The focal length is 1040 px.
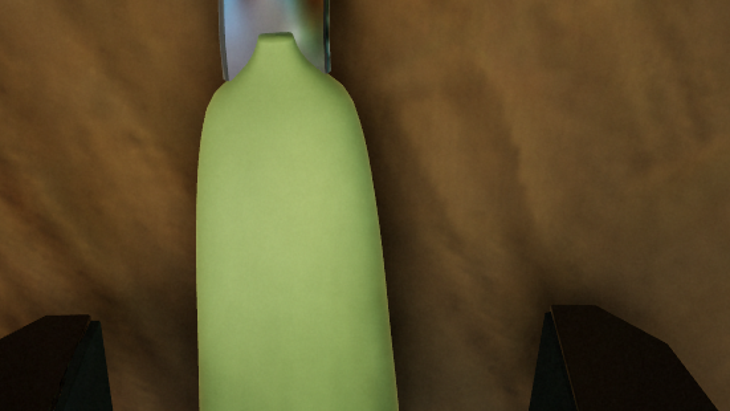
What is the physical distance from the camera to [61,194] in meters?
0.105

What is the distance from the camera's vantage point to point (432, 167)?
0.105 metres

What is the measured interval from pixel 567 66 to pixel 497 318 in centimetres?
3.0

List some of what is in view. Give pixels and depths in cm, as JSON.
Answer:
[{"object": "spoon", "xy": [305, 228], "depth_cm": 9.3}]

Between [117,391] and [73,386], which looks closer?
[73,386]

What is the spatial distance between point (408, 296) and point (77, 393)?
37mm

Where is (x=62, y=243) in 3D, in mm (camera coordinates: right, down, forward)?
(-32, 4, 109)

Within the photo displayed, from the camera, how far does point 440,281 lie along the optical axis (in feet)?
0.368

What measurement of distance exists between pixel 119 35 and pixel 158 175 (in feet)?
0.050

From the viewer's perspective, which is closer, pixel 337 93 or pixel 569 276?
pixel 337 93

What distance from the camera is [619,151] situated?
10.4 cm

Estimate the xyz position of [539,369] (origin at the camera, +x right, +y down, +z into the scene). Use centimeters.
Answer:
(1.8, 1.7, 10.7)

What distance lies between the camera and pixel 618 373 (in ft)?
0.316

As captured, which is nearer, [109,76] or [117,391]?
[109,76]

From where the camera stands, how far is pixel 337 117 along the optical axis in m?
0.091

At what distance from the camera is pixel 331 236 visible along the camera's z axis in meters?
0.094

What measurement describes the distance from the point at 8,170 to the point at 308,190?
3.3cm

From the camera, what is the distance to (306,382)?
0.328 feet
